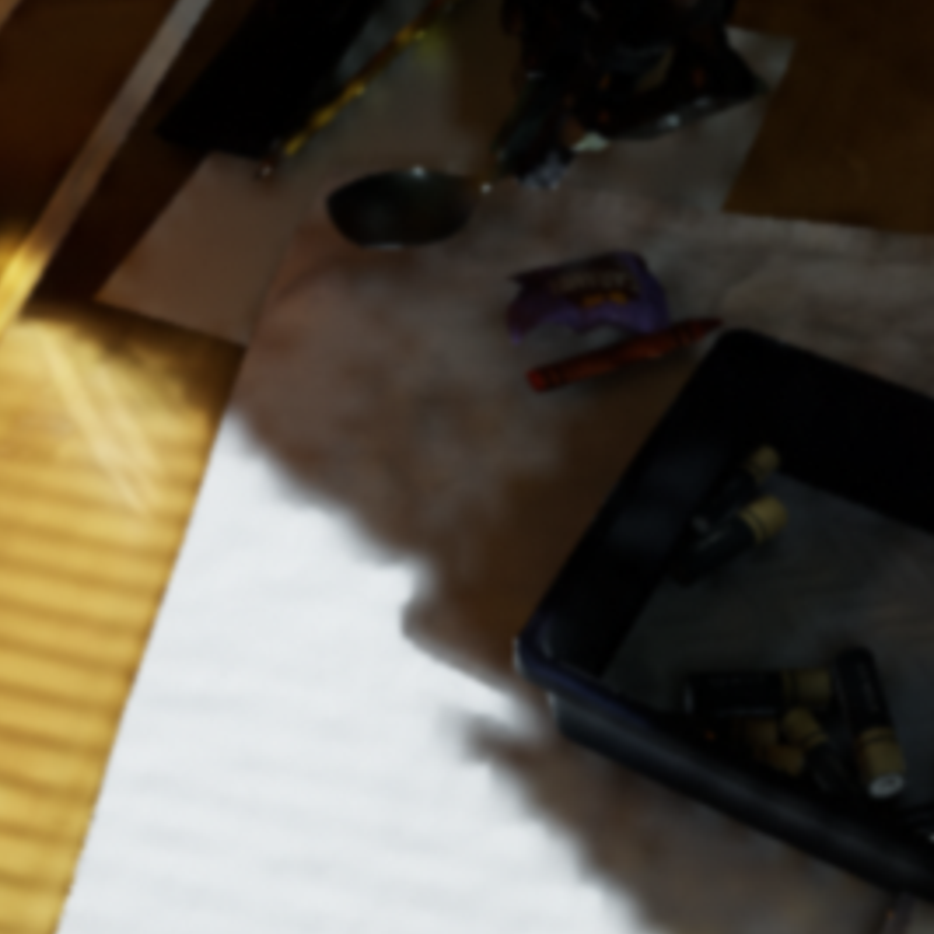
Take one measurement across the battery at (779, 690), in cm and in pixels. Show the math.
Physical size ≈ 4.8 cm
Edge pixels: (686, 690), (832, 690)
Size in the image = 832 - 686 = 146 px
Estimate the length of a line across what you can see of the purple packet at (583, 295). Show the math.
Physical size ≈ 6.2 cm
Edge pixels: (514, 299), (664, 291)
Size in the image = √((664 - 514)² + (299 - 291)²) = 150 px
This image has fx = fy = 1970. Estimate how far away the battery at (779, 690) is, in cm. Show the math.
Distance from the camera = focal length · physical size / size in the image = 1970 · 4.8 / 146 = 64.8 cm
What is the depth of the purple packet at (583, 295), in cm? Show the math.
Distance from the camera = focal length · physical size / size in the image = 1970 · 6.2 / 150 = 81.4 cm
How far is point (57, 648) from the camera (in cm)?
66.3
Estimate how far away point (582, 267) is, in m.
0.787
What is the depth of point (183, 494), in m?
0.715
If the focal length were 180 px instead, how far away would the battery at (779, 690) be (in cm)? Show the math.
Distance from the camera = focal length · physical size / size in the image = 180 · 4.8 / 146 = 5.9 cm
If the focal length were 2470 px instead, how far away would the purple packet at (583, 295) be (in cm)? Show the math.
Distance from the camera = focal length · physical size / size in the image = 2470 · 6.2 / 150 = 102.1 cm
